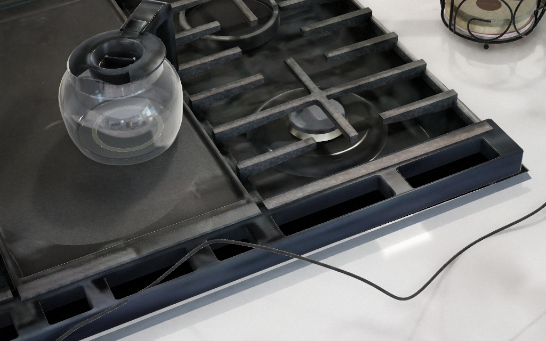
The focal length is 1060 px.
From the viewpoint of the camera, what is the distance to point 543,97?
115.1 cm

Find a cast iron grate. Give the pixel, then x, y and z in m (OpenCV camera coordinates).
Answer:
[369,81], at (0.102, -0.094, 1.130)

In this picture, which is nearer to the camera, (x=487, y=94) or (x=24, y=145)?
(x=24, y=145)

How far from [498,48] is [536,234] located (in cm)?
29.7

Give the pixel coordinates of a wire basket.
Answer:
[480,40]

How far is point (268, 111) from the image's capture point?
1.099 metres

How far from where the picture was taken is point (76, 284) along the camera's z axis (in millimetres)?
933

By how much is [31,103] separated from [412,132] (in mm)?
409

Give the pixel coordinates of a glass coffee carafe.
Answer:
(116, 90)

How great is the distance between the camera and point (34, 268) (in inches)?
37.61

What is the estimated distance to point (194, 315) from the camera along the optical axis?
941mm

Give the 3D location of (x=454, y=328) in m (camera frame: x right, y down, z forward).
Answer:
(0.157, 0.137, 0.922)

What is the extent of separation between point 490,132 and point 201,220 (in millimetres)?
306

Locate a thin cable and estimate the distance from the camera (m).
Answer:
(342, 272), 0.888 m

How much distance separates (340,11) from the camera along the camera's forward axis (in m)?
1.284

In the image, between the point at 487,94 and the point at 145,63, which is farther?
the point at 487,94

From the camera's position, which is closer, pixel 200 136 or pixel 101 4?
pixel 200 136

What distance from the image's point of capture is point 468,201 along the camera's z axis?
1023 millimetres

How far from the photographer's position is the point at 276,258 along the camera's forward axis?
973 millimetres

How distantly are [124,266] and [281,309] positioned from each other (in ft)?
0.476

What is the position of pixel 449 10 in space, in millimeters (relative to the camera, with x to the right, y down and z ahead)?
(204, -184, 1225)
